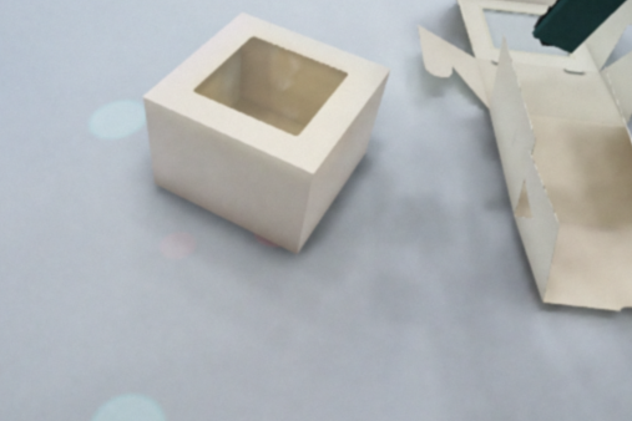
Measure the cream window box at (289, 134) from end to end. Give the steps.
Real span: about 14.8 cm
Opposite edges: (168, 74), (355, 167)
Span in the image = sqrt((355 - 168)^2 + (167 - 74)^2) = 209 px
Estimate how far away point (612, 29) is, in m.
0.541
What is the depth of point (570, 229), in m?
0.403
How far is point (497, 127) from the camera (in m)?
0.451
